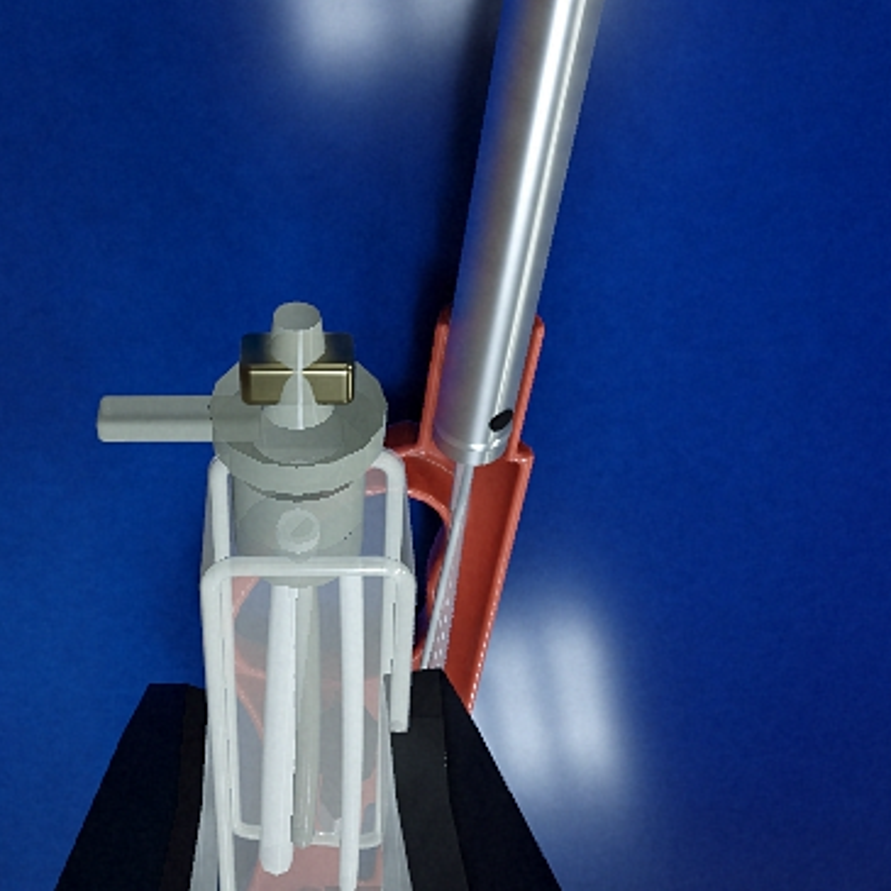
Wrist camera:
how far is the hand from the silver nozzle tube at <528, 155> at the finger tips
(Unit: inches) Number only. 2.4
